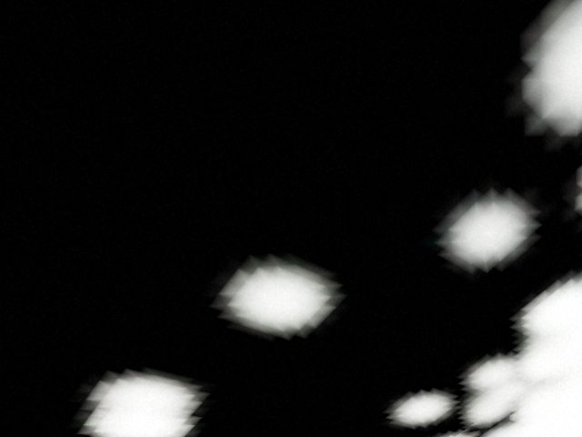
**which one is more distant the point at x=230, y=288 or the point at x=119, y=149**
point at x=230, y=288

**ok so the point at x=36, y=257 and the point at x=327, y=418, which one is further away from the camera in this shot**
point at x=327, y=418

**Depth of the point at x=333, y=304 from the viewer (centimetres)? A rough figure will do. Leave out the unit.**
83

